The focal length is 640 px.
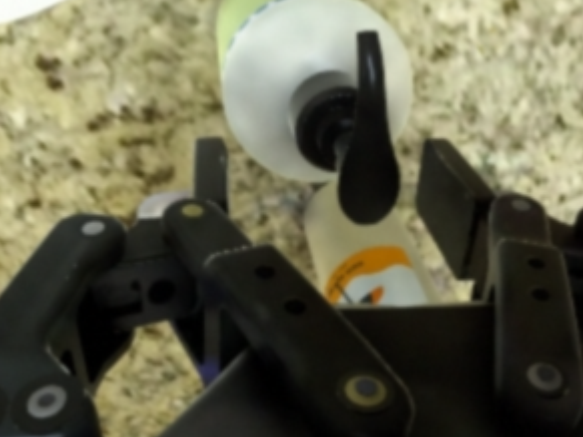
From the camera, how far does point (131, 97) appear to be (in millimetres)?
320

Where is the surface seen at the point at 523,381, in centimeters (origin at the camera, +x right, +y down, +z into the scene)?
(3.0, 2.1, 7.6)

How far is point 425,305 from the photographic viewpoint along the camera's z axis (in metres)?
0.103

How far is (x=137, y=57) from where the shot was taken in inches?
12.18

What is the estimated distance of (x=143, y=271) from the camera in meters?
0.112

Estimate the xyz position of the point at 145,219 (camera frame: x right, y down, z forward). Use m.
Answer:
(-0.029, 0.000, 0.125)

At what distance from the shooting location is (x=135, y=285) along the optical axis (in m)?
0.113

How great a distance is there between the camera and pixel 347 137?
0.171 m

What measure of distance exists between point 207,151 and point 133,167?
0.203 metres

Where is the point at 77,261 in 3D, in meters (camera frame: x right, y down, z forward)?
(-0.035, 0.007, 0.101)

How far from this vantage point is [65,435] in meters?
0.070

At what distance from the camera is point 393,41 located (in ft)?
0.663

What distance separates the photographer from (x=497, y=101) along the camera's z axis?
346 mm
